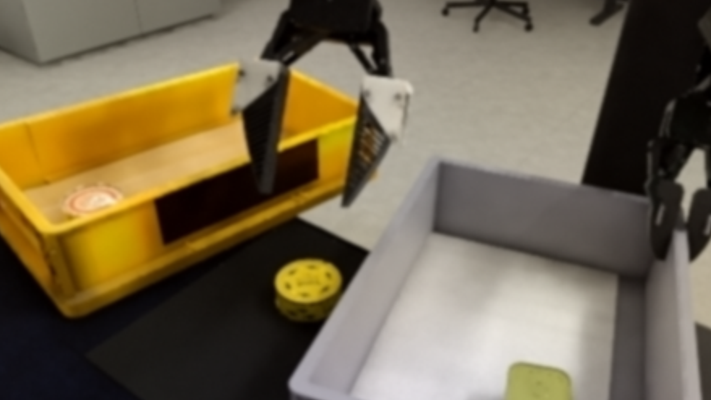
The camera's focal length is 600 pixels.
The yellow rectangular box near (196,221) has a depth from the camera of 733 millimeters.
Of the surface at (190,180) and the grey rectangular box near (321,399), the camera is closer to the grey rectangular box near (321,399).
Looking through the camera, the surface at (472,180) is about 734 millimeters away.
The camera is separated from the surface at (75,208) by 784 millimeters.
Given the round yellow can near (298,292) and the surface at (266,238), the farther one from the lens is the surface at (266,238).
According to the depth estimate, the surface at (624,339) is 630 millimeters from the camera.
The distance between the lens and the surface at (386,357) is 608 millimeters.
